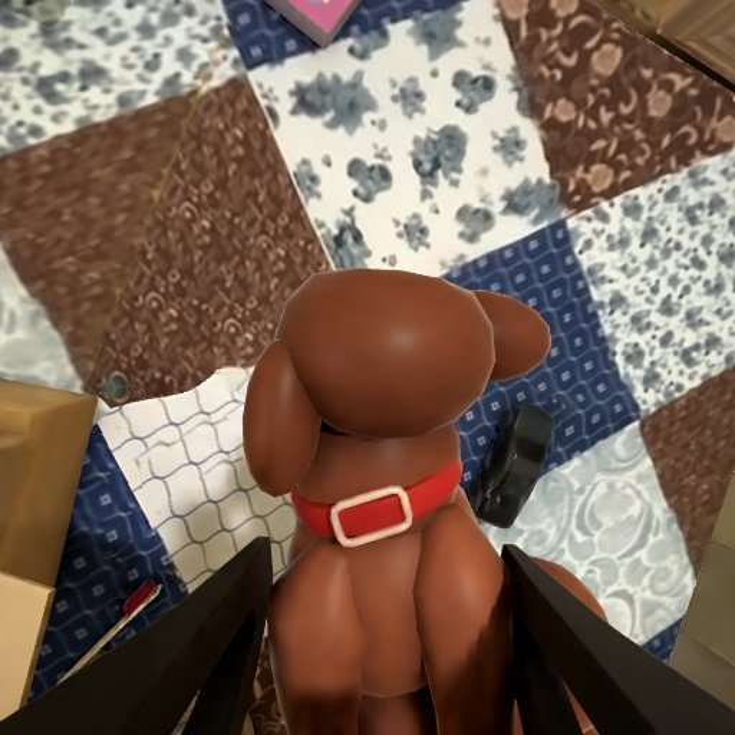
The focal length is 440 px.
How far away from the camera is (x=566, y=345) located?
0.388 meters

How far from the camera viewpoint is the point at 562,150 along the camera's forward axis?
0.380 meters

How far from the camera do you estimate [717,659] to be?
133.6 cm

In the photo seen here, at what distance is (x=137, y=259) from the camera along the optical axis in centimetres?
31.4

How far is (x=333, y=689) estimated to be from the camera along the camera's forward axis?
91 millimetres

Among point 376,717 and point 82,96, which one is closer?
point 376,717

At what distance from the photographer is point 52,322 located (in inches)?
12.00

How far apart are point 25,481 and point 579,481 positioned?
1.338 ft

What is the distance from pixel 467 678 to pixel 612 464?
1.243 ft

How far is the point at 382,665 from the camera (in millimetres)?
94

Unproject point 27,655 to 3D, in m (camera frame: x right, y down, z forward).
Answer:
(-0.089, 0.075, 0.115)

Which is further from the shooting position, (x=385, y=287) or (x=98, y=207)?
(x=98, y=207)

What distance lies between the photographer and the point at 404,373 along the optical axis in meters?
0.075

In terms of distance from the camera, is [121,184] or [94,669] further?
[121,184]

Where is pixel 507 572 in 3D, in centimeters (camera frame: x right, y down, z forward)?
(3.0, 4.4, 9.4)

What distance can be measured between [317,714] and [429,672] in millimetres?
25

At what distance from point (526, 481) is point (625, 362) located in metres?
0.154
